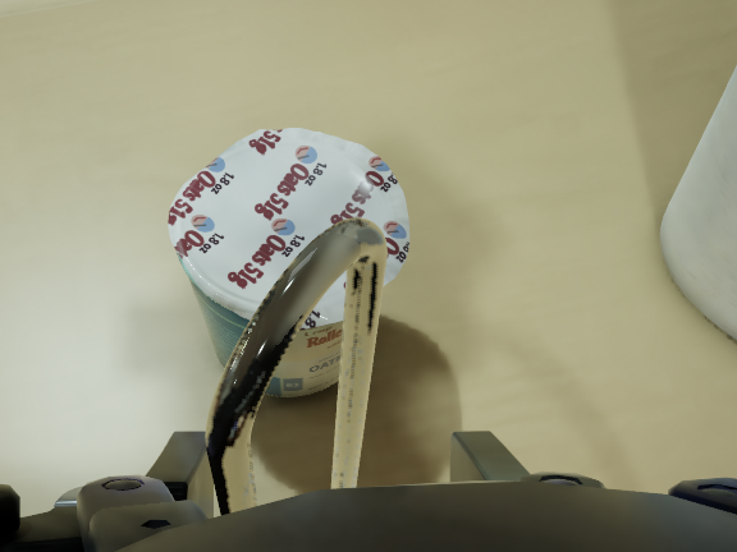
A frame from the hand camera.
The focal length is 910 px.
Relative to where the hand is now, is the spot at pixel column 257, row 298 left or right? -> Left.
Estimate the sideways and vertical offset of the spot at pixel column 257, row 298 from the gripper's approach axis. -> Left 1.9 cm, up 2.2 cm.
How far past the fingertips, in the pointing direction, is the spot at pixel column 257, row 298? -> Approximately 17.4 cm.
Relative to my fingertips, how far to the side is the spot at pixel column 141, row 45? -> Left 9.5 cm.
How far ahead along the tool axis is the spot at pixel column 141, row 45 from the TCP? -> Approximately 37.9 cm.
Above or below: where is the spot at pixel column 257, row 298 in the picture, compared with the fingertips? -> Above.
